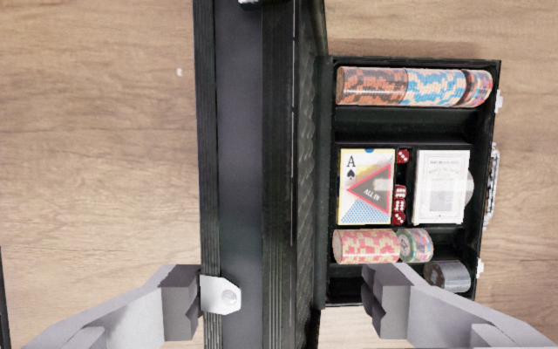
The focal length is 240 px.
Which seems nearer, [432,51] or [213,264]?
[213,264]

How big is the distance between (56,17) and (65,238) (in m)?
0.254

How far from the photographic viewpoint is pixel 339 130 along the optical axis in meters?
0.296

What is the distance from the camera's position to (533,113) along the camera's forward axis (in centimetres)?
31.9

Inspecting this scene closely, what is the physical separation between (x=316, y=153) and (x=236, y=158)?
0.646 ft

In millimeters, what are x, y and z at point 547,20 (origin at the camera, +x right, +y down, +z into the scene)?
(340, -195, 305)

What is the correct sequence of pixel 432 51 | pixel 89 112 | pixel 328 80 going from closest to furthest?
pixel 328 80, pixel 89 112, pixel 432 51

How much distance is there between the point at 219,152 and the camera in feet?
0.249

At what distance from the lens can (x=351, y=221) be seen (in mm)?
288

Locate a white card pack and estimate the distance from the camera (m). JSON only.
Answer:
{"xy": [422, 168], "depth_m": 0.287}

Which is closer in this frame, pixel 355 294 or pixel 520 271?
pixel 355 294

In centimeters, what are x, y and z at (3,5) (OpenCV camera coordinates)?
(-29.7, -18.2, 25.9)

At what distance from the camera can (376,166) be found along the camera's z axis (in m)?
0.282

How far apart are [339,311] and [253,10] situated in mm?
366

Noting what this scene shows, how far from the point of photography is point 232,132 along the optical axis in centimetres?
7.4

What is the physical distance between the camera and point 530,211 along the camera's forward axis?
1.102 ft

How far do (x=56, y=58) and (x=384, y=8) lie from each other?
1.256ft

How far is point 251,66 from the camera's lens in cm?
7.1
